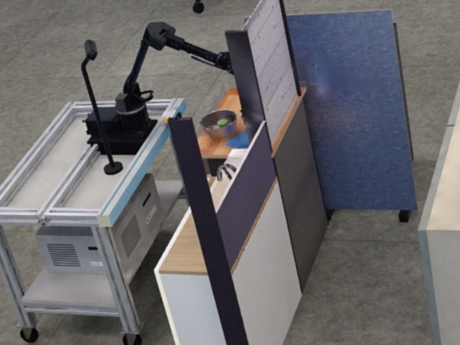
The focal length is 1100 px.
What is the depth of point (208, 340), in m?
3.025
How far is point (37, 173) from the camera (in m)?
3.461
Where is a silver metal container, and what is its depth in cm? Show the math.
Position in the image: (211, 120)
Edges: (200, 124), (236, 124)
Apparent size = 236 - 200 = 36 px
True size ≈ 11.4 cm
Depth = focal length × true size / apparent size = 1100 × 11.4 / 36 = 348.3 cm
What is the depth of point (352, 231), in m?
3.651
